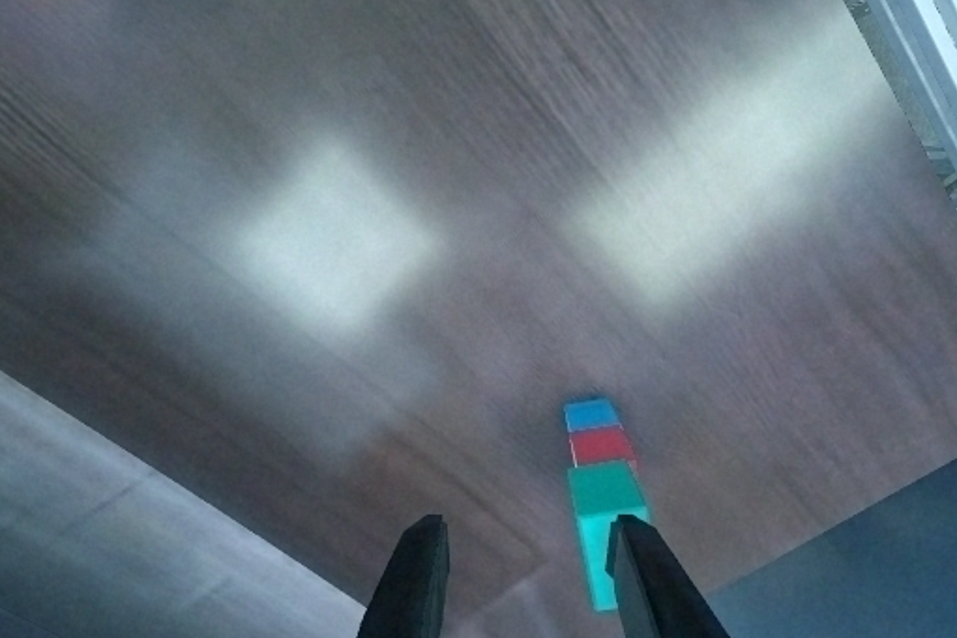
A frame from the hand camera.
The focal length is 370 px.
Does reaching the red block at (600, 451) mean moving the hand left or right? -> Going by the photo, right.
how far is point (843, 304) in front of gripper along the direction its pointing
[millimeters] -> About 113 millimeters along the axis.
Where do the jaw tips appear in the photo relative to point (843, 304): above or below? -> In the photo, the jaw tips are below point (843, 304).
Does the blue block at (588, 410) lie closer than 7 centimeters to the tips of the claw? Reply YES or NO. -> NO
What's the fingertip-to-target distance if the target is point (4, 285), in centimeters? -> I'd put it at 32.1 centimeters.
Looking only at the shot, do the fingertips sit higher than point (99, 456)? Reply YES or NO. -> NO.
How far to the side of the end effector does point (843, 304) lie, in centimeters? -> I'd say 18.8 centimeters to the right.
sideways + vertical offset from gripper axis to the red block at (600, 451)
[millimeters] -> In the tool frame, pointing the fingers straight at the red block at (600, 451) calls for a shift of 41 millimeters to the right and 24 millimeters down.
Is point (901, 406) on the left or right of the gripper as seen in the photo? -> Pretty sure it's right.
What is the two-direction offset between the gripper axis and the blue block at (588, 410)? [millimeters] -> The gripper should go 44 millimeters to the right and 25 millimeters down.
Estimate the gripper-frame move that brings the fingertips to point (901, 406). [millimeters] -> In the end effector's frame, the offset from the fingertips to point (901, 406) is 244 millimeters to the right, 28 millimeters down and 114 millimeters forward.
